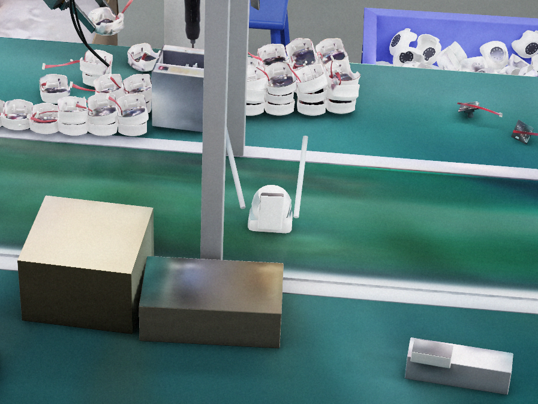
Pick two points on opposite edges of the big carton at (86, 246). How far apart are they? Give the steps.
True size: about 25.4 cm
Opposite edges: (77, 327), (92, 201)
Size in the image = sqrt((92 - 77)^2 + (327 - 201)^2) = 127 px
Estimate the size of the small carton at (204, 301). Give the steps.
True size: about 26.8 cm
Opposite edges: (140, 298), (281, 305)
Size in the image = sqrt((281 - 140)^2 + (305 - 298)^2) = 141 px
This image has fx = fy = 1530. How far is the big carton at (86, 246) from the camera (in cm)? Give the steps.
Depth = focal length * true size / size in the image = 1530 * 25.4 / 127 = 306.0 cm
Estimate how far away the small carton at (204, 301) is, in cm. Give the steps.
Depth = focal length * true size / size in the image = 1530 * 26.8 / 141 = 290.8 cm
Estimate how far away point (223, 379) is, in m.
2.842
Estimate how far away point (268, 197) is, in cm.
313.5
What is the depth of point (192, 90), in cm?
345.4
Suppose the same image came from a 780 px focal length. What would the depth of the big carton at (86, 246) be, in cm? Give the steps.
Depth = focal length * true size / size in the image = 780 * 25.4 / 127 = 156.0 cm
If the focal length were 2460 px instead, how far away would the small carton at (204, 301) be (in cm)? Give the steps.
Depth = focal length * true size / size in the image = 2460 * 26.8 / 141 = 467.6 cm
